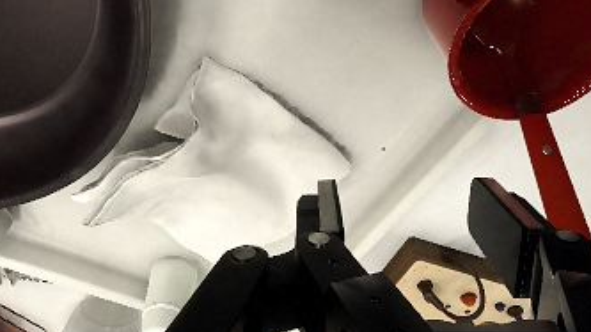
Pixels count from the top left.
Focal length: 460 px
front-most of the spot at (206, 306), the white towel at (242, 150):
spot at (206, 306)
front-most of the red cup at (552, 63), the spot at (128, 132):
red cup at (552, 63)
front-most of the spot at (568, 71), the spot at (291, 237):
spot at (568, 71)
